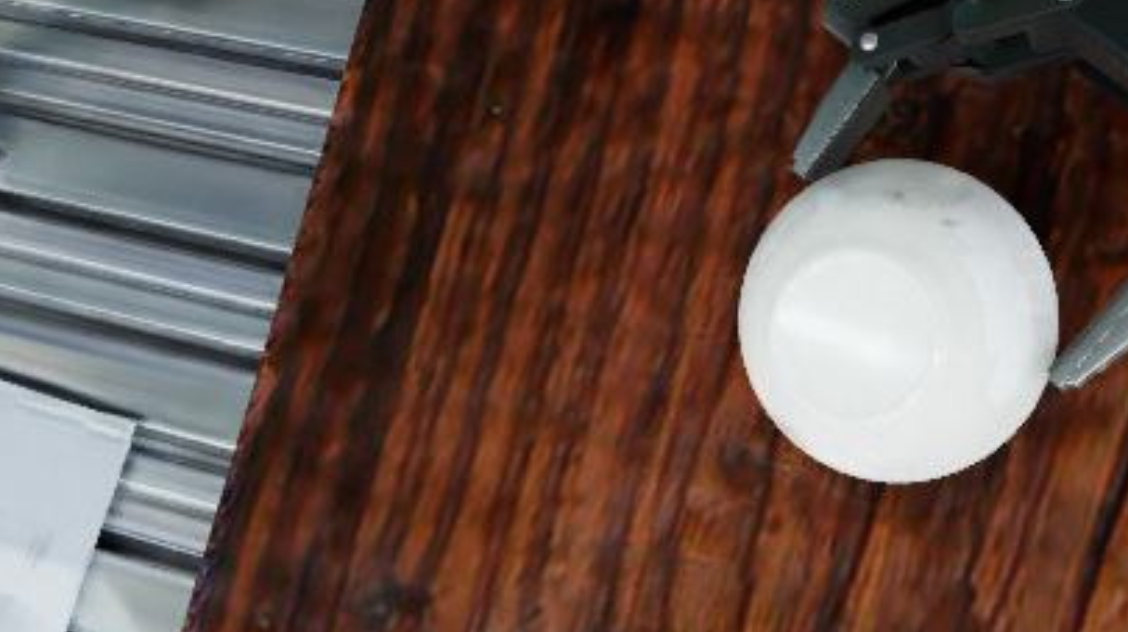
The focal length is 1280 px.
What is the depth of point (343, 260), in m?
0.48
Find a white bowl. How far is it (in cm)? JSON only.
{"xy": [884, 377], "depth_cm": 36.4}
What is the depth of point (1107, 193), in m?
0.43
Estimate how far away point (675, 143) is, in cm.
46.6
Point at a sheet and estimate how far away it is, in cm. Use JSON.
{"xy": [123, 430], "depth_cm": 48.8}
